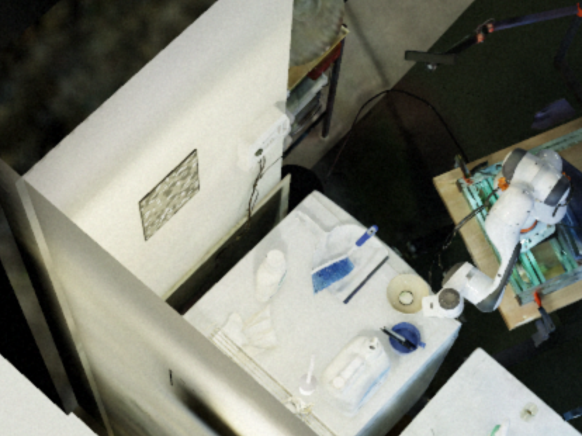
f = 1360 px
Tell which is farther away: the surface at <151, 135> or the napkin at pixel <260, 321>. The napkin at pixel <260, 321>.
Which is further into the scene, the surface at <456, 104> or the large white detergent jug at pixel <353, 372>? The surface at <456, 104>.
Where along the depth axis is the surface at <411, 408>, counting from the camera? 550 cm.
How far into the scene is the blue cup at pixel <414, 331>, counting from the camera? 453 cm.
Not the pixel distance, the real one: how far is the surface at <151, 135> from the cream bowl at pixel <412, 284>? 140 cm.
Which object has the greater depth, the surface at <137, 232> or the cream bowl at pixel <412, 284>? The cream bowl at pixel <412, 284>.
